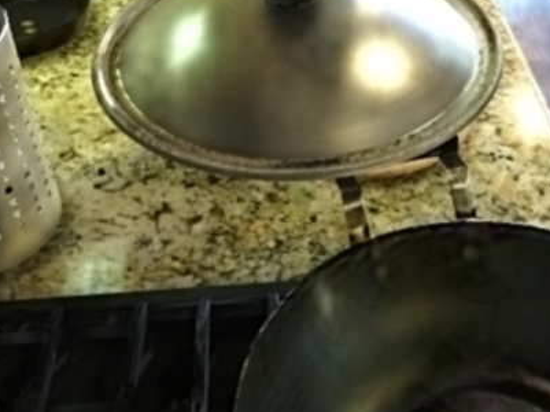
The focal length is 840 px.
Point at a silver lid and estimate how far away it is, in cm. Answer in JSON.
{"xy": [198, 85], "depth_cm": 49.6}
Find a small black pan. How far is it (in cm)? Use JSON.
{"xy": [36, 10], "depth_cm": 95.7}
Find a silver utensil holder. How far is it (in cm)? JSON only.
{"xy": [26, 197], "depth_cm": 62.1}
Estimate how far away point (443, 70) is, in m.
0.51
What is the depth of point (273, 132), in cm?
47.2
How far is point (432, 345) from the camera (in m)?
0.50
